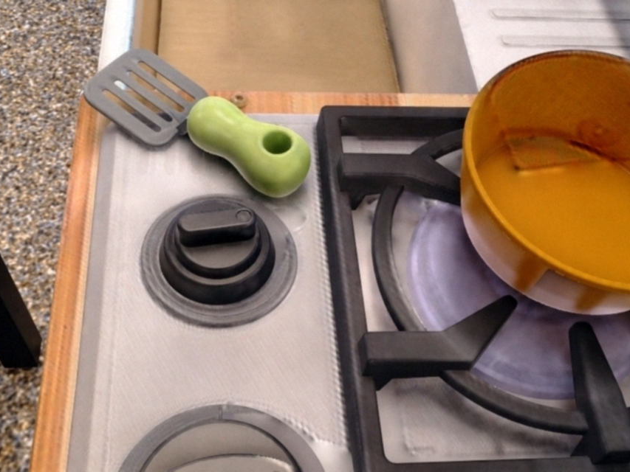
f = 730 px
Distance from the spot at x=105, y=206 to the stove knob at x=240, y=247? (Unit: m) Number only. 0.054
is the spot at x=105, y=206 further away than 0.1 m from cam yes
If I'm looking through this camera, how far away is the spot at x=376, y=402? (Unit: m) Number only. 0.200
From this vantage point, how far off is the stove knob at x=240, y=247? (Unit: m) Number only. 0.219
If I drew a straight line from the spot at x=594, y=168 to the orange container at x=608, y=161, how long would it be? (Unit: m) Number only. 0.007
